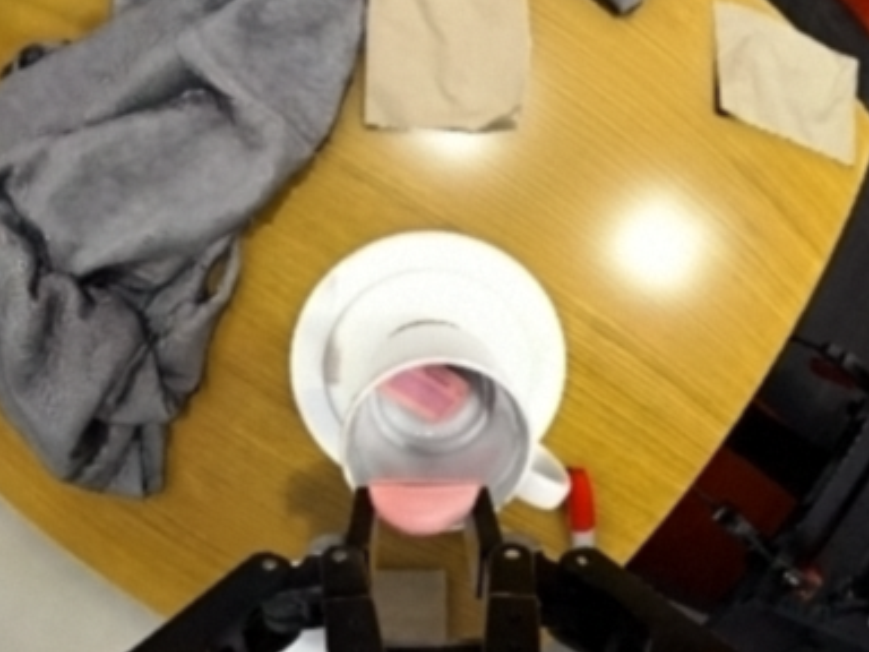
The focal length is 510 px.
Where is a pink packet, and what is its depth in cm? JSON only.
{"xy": [419, 515], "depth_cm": 14.8}
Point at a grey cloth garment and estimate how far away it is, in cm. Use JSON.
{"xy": [145, 125], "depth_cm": 25.8}
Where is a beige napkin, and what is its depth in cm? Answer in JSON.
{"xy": [797, 91], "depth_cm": 29.1}
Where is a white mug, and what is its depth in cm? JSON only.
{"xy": [505, 458], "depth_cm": 24.7}
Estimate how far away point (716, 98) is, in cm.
29.9
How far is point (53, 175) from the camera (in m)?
0.242
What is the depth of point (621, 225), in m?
0.321
